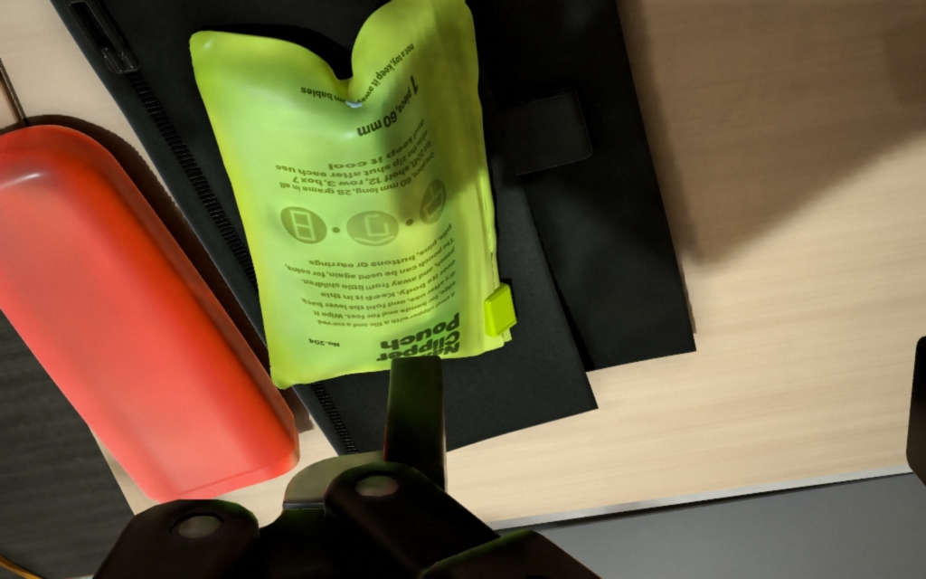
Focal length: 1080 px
Aligning the fingers with the green packet at pixel (368,201), as seen in the wrist camera, takes a vertical move of 16 mm up.
Measured left/right from the fingertips, the green packet at pixel (368,201) sits 50 mm to the left.
The jaws are nearer to one of point (363,97) and point (808,112), namely point (363,97).
